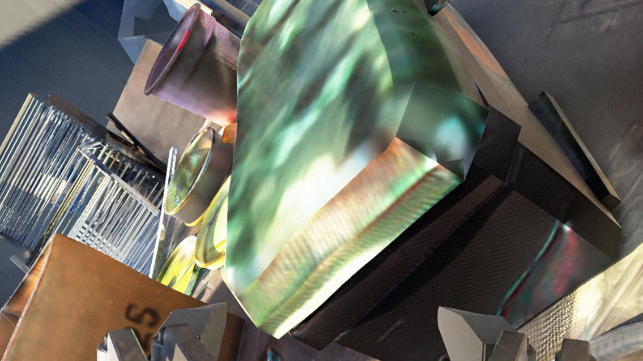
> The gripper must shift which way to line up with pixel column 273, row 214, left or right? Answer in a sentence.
In the photo, pixel column 273, row 214 is found to the left of the gripper.
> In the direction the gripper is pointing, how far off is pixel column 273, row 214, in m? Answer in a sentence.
The forward offset of pixel column 273, row 214 from the gripper's fingertips along the approach axis is 0.061 m.
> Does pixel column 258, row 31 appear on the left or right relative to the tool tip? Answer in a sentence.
To grasp pixel column 258, row 31, the jaws have to slide left.
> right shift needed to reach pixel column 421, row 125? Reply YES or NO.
YES
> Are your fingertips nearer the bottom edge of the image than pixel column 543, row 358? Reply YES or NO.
NO.
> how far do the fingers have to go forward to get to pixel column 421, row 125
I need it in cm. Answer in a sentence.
Depth-wise, along the approach, pixel column 421, row 125 lies in front of the fingers by 1.8 cm.
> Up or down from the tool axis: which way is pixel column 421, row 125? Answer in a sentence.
To aim directly at pixel column 421, row 125, the end effector must shift, in its own frame, up.
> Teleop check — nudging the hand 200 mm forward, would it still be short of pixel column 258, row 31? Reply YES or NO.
YES
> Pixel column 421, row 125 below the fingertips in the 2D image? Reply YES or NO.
NO.
